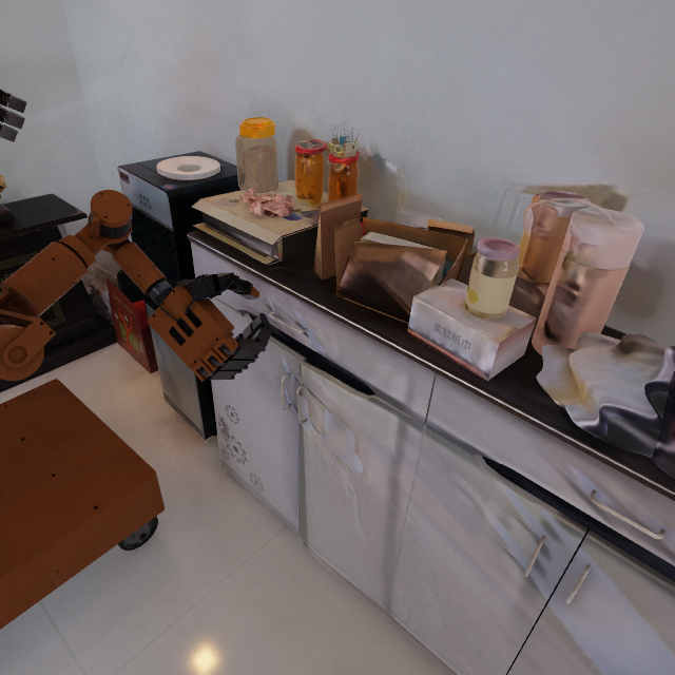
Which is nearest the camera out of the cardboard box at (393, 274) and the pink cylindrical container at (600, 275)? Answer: the pink cylindrical container
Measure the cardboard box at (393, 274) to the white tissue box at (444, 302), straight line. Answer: 12.2cm
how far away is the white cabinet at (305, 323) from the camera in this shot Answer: 108.4cm
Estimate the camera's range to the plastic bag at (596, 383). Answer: 74.1cm
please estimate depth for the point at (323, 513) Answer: 136.2cm
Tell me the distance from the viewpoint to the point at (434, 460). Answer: 98.4cm
